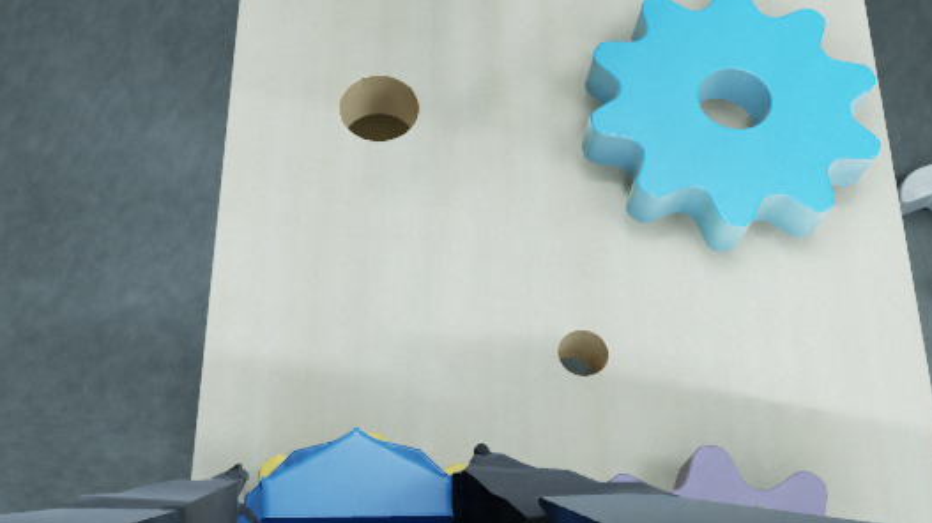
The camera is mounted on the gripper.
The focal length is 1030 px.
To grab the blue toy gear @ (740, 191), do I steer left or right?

right

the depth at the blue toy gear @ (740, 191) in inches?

~7.1 inches

